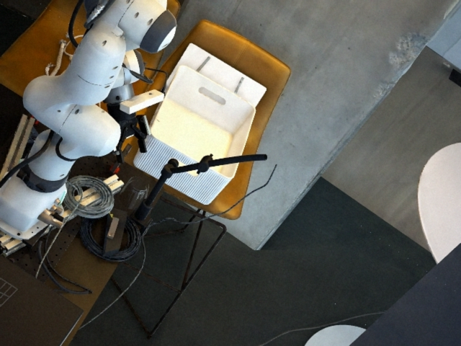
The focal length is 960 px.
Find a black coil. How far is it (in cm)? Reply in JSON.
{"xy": [97, 251], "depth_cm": 257.6}
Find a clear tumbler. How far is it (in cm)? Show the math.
Pixel: (140, 191)
Endpoints: (124, 206), (144, 179)
Span in the image = sqrt((144 - 124)**2 + (206 - 179)**2) = 34 px
Real span ~ 9.4 cm
Distance = focal length * real span / span in the image = 960 * 9.4 / 34 = 265.4 cm
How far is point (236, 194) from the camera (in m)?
3.070
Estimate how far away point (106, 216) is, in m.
2.673
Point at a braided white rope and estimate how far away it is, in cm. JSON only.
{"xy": [58, 62], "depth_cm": 310.4}
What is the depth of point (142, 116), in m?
2.679
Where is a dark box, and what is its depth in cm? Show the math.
Pixel: (116, 223)
Endpoints: (105, 231), (123, 235)
Span in the image = sqrt((123 - 105)**2 + (235 - 231)**2) = 18 px
Real span ~ 4.8 cm
Distance = focal length * real span / span in the image = 960 * 4.8 / 18 = 256.0 cm
